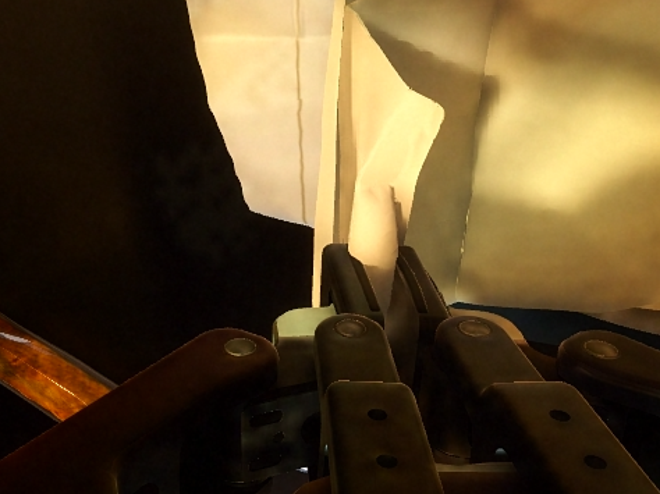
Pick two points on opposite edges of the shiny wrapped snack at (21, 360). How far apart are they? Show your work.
Actual size ≈ 3.3 cm
Edge pixels: (5, 386), (38, 335)
Size in the image = sqrt((38 - 5)^2 + (386 - 335)^2) = 61 px
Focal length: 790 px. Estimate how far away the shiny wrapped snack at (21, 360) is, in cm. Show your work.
Distance = focal length * actual size / size in the image = 790 * 3.3 / 61 = 42.7 cm
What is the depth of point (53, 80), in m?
0.329
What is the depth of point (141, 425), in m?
0.101
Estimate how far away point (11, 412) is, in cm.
41.4
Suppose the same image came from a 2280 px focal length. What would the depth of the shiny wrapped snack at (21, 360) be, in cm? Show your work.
Distance = focal length * actual size / size in the image = 2280 * 3.3 / 61 = 123.3 cm
